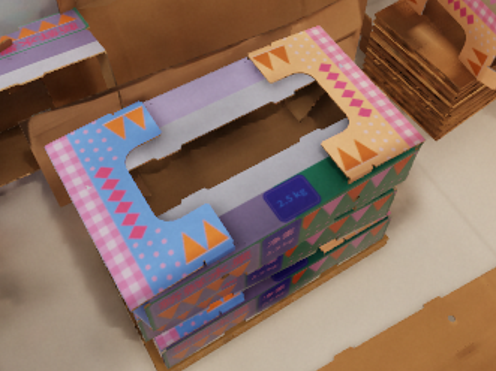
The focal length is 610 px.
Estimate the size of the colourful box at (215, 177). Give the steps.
Actual size ≈ 41.7 cm
Opposite edges: (93, 242), (380, 91)
Size in pixels = sqrt((380 - 93)^2 + (242 - 91)^2) = 324 px
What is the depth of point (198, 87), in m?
0.83
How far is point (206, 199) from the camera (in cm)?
73.9
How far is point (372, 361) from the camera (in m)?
0.94
